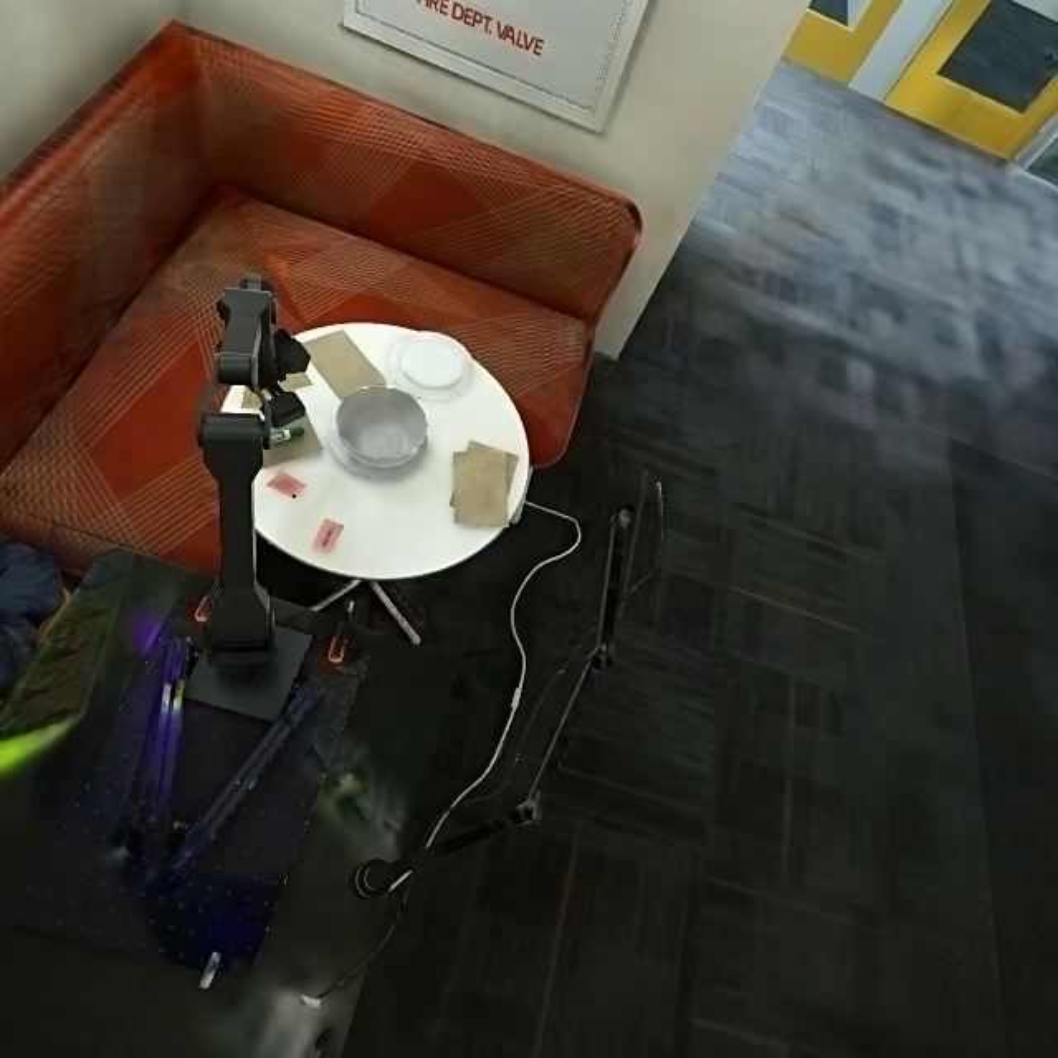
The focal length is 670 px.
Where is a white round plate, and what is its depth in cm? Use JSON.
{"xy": [414, 362], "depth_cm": 143.7}
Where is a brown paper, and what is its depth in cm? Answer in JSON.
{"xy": [481, 470], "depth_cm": 136.1}
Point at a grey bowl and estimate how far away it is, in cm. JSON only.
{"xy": [364, 425], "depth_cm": 134.0}
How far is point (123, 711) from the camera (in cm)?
96.7
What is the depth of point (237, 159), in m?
1.829
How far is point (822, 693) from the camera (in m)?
2.166
